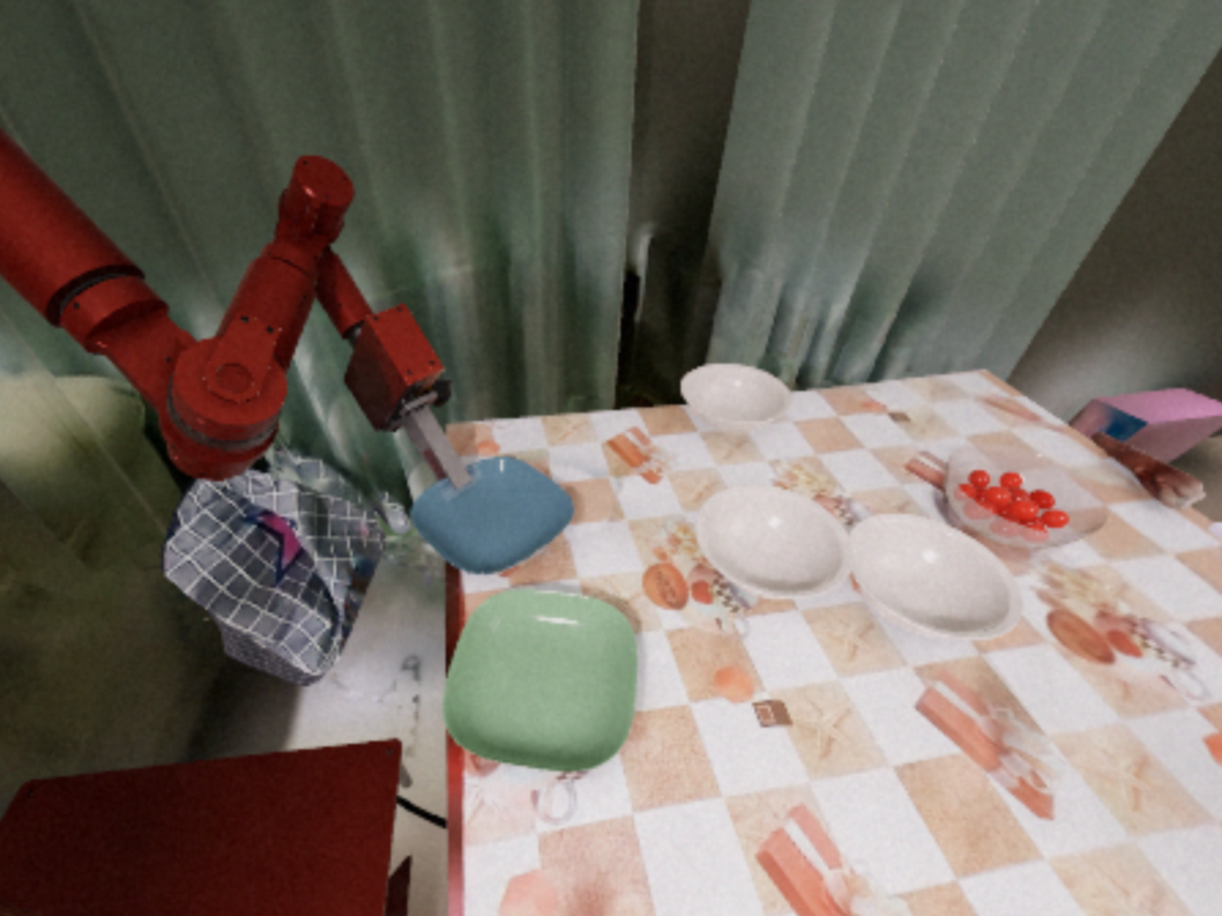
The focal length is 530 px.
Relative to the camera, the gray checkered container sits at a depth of 40.4 in.
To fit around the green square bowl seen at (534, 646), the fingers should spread 5.7 in.
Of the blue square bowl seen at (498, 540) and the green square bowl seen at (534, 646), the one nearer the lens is the green square bowl.
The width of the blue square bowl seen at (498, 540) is 5.7 in.
